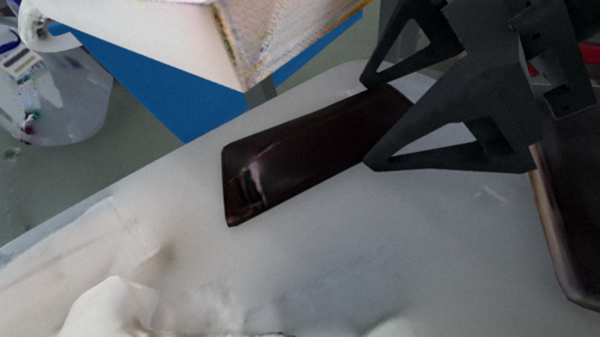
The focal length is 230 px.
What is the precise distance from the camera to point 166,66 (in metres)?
0.597

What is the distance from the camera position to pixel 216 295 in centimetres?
12.2

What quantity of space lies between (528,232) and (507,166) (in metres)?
0.038

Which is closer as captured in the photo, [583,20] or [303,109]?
[583,20]

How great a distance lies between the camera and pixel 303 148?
171 mm

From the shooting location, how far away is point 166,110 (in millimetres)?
641

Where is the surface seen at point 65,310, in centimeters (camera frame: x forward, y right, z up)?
(13.1, -13.2, -8.0)

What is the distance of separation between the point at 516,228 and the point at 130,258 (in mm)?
221

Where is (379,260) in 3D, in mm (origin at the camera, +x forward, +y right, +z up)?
(121, 41, -48)

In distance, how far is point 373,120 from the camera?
17.7cm

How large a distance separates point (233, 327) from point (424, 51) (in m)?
0.241

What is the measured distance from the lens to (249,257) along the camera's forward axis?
0.133 meters

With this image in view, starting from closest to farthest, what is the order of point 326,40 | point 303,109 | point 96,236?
1. point 96,236
2. point 303,109
3. point 326,40

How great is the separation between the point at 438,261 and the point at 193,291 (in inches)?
5.07

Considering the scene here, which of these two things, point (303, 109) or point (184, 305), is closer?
point (184, 305)

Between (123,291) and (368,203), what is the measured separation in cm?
13.4

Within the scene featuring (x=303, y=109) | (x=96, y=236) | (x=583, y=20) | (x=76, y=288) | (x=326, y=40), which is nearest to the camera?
(x=583, y=20)

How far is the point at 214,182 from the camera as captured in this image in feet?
0.574

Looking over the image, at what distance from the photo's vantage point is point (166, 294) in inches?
4.99

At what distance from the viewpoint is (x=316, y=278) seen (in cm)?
12.0

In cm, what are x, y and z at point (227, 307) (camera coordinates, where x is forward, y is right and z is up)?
(11.8, -3.6, -7.0)

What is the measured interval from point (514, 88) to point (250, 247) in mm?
140
